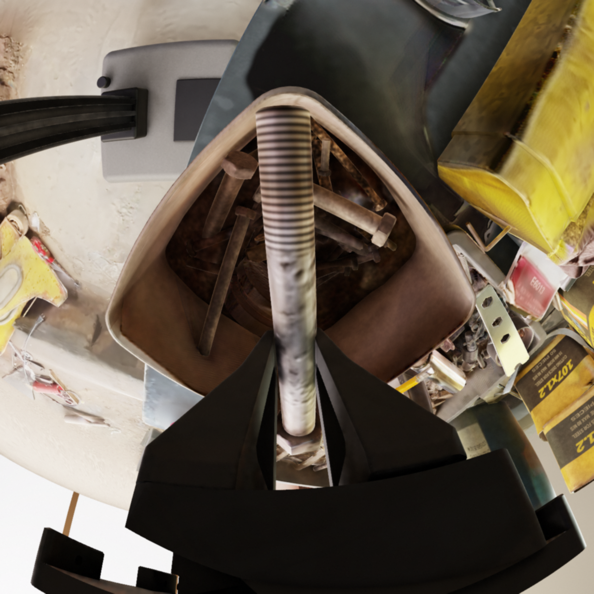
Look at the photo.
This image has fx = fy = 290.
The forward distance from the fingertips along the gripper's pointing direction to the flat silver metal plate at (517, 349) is 0.072 m.
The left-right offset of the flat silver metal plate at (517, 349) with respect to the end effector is 0.234 m to the right.
